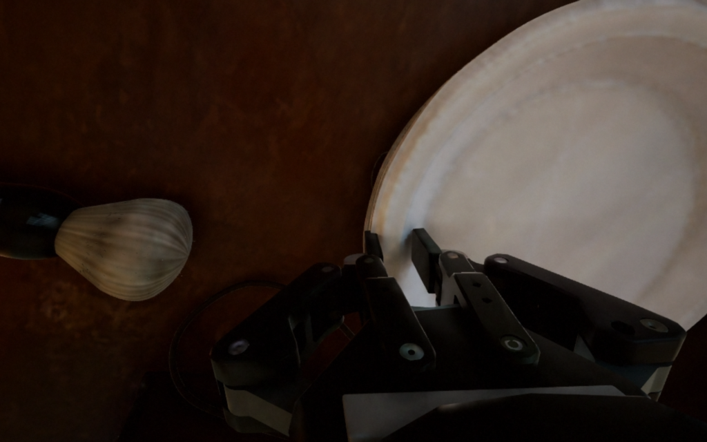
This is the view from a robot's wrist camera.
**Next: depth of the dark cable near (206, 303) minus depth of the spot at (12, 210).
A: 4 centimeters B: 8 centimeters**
B

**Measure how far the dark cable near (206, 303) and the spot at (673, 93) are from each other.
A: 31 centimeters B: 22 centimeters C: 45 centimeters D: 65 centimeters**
A

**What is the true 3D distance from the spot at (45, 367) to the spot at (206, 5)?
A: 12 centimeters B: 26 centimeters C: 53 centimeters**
B

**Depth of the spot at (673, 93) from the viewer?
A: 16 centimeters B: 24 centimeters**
A

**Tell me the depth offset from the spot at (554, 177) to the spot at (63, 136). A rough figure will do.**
-4 centimeters

